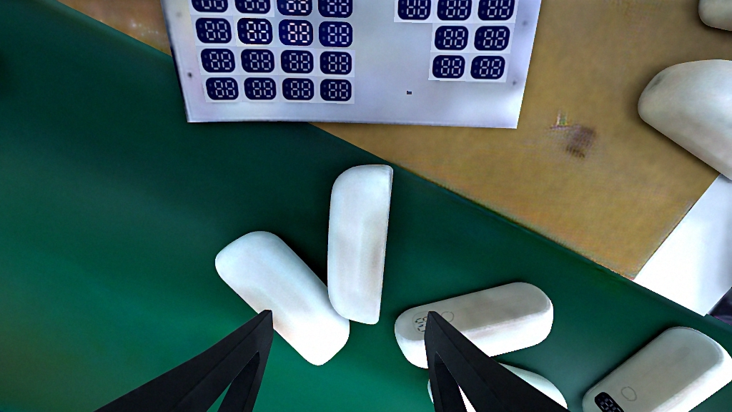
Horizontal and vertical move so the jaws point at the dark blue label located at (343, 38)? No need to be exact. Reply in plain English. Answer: You'd go 0 inches to the left and 5 inches up.
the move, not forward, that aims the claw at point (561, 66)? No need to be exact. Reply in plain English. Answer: Correction is 5 inches to the right and 4 inches up.
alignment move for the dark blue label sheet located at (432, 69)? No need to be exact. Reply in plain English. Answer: 2 inches to the right and 4 inches up should do it.
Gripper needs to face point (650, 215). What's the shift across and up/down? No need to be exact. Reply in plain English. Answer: Move the gripper 8 inches to the right and 0 inches up.
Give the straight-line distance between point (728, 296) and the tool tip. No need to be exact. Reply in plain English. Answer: The gap is 12 inches.
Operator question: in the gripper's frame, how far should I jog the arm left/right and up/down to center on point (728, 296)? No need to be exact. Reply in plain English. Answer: To line the gripper up with point (728, 296) in its own frame, it should move 11 inches to the right and 2 inches down.
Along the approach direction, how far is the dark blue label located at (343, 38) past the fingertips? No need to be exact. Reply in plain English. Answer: It's 4 inches.
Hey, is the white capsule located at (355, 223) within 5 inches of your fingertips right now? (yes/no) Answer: Yes.
